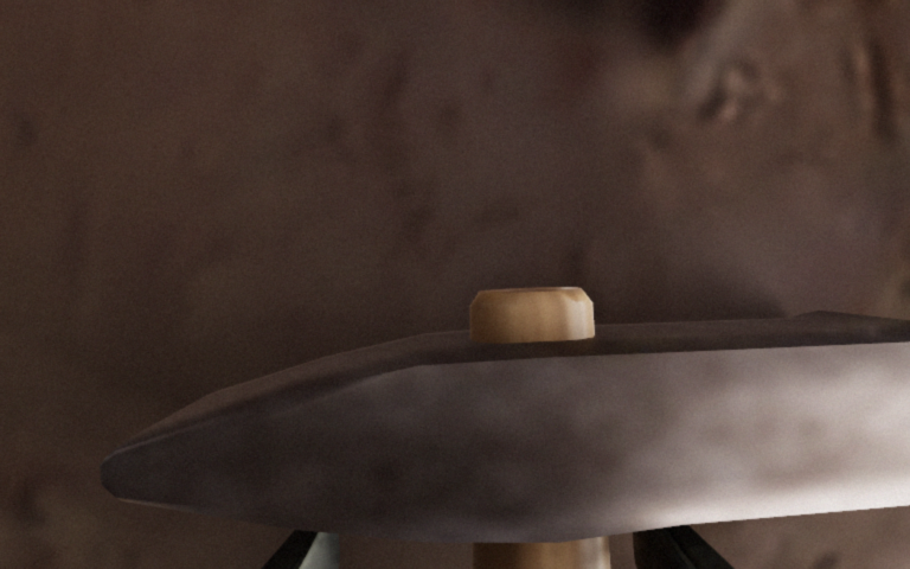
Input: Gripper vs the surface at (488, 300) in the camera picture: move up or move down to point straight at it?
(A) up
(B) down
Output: (A)
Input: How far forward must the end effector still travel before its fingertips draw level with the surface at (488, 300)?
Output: 0.6cm.
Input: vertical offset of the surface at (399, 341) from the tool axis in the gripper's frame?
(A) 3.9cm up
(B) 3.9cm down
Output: (A)
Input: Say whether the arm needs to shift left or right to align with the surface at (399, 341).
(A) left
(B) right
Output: (A)
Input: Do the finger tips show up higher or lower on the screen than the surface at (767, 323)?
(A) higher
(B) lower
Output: (B)
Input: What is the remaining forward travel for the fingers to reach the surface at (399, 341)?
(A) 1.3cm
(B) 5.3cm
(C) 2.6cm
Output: (A)
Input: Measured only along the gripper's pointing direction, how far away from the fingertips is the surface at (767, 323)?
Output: 1.5cm.
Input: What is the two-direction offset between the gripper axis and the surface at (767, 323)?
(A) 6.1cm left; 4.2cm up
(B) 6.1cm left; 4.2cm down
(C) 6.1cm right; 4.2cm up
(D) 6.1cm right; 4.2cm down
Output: (C)
